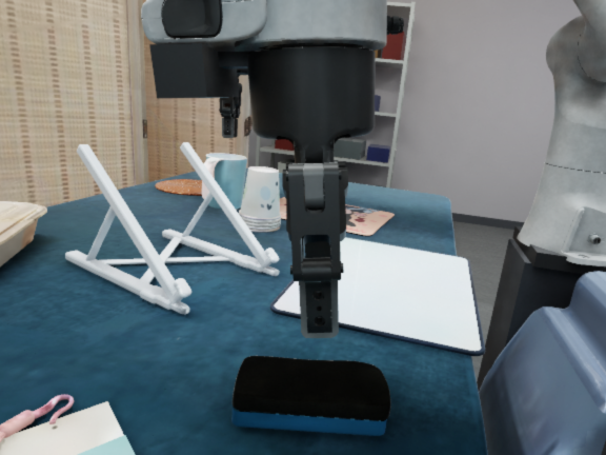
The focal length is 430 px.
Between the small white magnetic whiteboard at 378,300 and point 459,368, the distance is one hundred thirty-three millimetres.
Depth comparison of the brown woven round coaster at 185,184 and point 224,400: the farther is the brown woven round coaster at 185,184.
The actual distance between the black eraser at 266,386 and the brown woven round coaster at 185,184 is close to seven hundred seventy-three millimetres.
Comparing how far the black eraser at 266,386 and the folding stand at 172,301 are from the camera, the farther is the folding stand.
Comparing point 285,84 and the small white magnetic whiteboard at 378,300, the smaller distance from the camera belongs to point 285,84.
